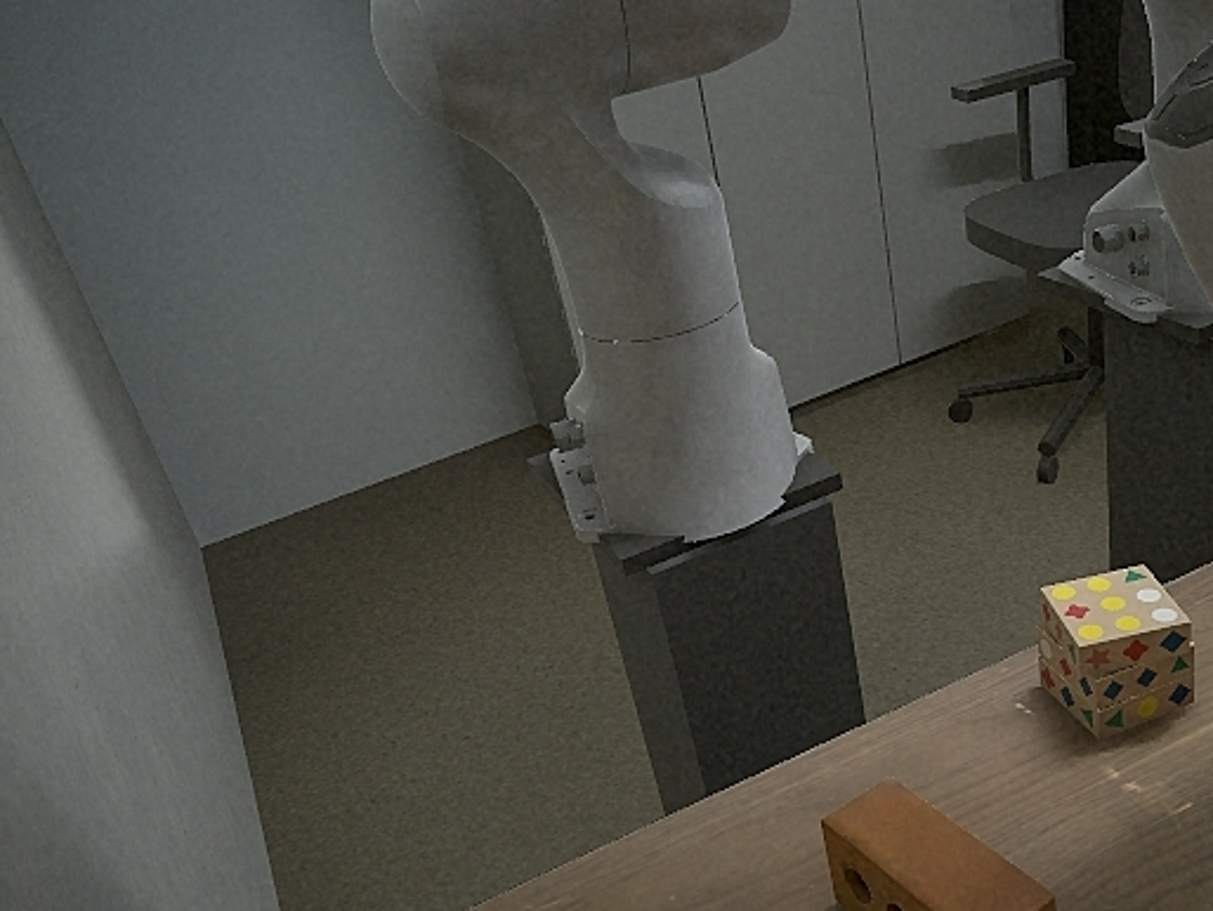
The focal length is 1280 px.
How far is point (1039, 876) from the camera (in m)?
0.567
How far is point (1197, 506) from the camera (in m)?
1.111
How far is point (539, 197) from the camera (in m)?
0.775
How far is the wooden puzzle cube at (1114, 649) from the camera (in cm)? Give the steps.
True size ≈ 7.8 cm
Opposite edges: (1098, 576), (1132, 726)
Size in the image = √((1132 − 1098)² + (726 − 576)²) = 154 px
Depth = focal length × true size ÷ size in the image = 1280 × 7.8 ÷ 154 = 64.8 cm
